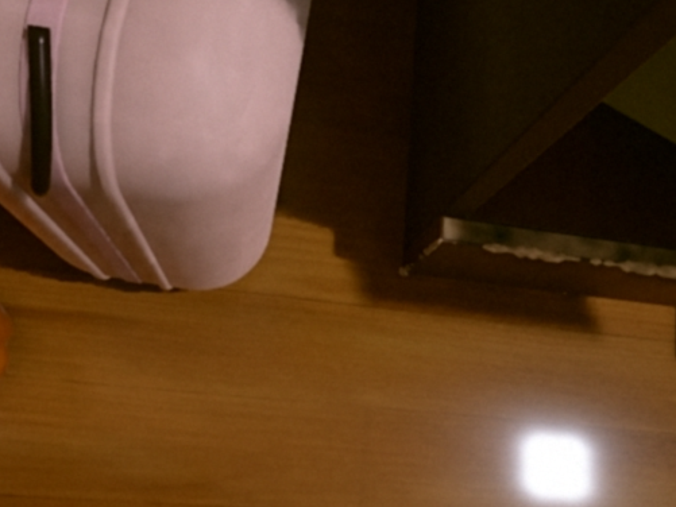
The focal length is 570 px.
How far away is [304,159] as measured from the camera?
41.4 centimetres

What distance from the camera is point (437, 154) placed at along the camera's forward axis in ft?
1.152

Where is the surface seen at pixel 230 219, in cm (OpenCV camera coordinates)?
(-4.3, -1.4, 23.1)

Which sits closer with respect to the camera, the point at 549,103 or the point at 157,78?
the point at 157,78

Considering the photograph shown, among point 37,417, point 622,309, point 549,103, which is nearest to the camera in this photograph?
point 549,103

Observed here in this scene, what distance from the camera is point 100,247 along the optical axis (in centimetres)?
26.4

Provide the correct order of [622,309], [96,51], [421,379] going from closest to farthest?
[96,51], [421,379], [622,309]

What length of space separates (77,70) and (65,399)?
0.799 feet

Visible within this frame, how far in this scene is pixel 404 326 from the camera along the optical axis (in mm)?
393

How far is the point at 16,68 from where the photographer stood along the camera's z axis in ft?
0.546

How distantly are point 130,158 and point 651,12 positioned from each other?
0.159 meters

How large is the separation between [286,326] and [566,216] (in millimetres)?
190

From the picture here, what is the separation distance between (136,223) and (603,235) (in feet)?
0.882

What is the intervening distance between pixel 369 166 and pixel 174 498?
0.254 metres

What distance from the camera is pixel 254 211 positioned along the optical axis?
9.61 inches

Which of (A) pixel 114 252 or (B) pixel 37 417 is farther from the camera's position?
(B) pixel 37 417

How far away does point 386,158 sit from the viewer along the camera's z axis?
0.425 meters

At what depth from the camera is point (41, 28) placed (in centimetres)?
16.1

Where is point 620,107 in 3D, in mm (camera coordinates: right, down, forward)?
(182, -94, 367)

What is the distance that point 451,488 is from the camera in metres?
0.369

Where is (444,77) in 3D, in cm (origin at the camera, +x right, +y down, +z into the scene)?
(6.7, -10.9, 35.8)

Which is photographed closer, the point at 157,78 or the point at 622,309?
the point at 157,78

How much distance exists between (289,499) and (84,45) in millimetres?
283
